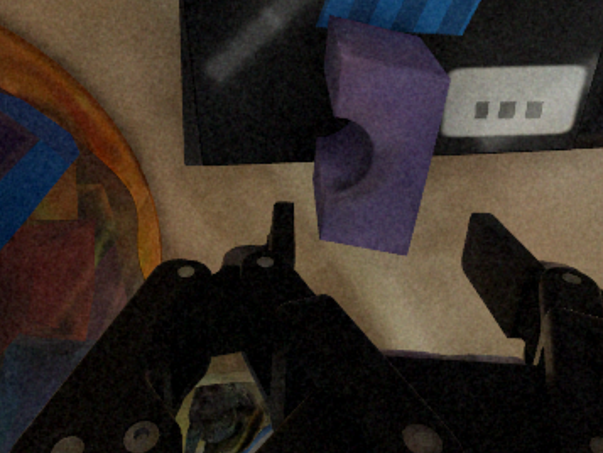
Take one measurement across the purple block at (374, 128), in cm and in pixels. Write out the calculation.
True size ≈ 7.7 cm
Edge pixels: (352, 244), (393, 30)
Apparent size = √((393 - 352)² + (244 - 30)²) = 218 px
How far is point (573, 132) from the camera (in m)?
0.21
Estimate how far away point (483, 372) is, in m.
0.09
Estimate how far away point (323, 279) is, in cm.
30.8
